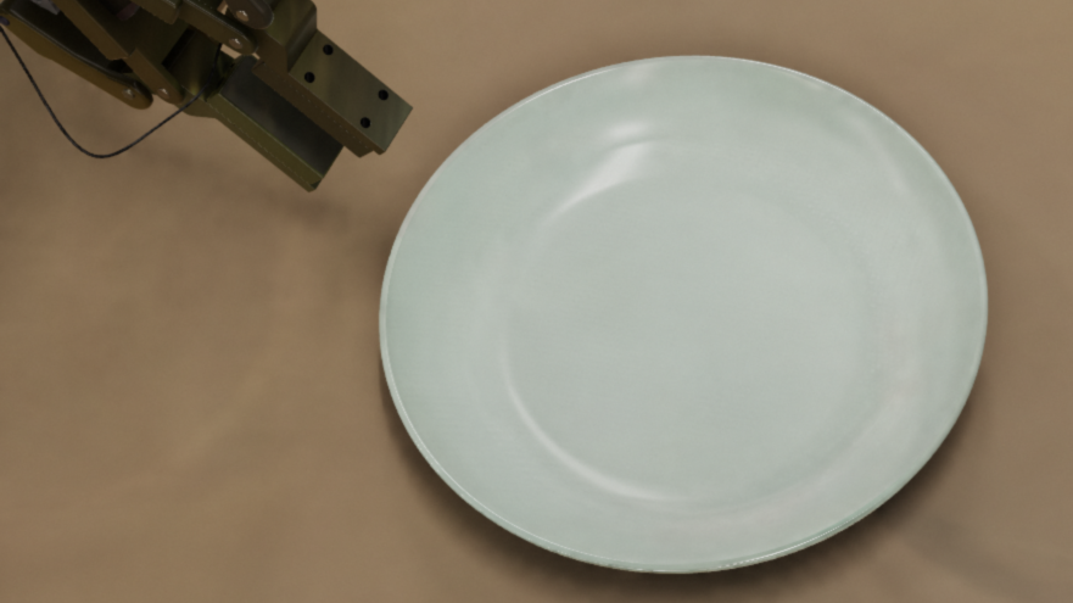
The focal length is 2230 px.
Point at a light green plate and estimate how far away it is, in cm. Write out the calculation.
Position in the image: (753, 398)
Edges: (379, 314), (987, 314)
Apparent size = 987 - 379 = 608 px
Actual size: about 19.9 cm
Distance from the camera = focal length * actual size / apparent size = 2230 * 19.9 / 608 = 73.0 cm
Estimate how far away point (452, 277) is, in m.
0.754
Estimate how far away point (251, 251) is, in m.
0.783
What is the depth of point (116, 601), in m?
0.706
